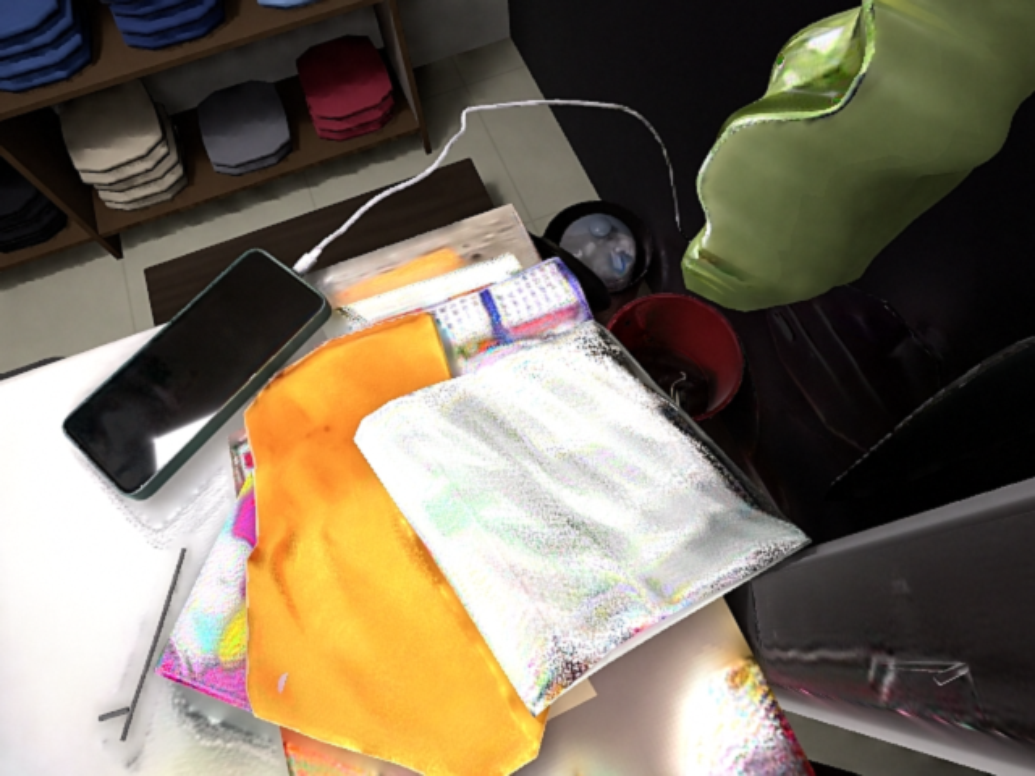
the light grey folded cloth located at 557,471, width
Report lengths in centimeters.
My estimate is 16.3 centimeters.
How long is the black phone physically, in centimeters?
16.4 centimeters end to end.
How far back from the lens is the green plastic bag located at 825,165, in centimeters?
It's roughly 38.3 centimeters from the lens.
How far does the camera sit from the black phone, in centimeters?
Somewhere near 38.7 centimeters.
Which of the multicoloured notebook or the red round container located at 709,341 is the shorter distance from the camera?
Looks like the multicoloured notebook.
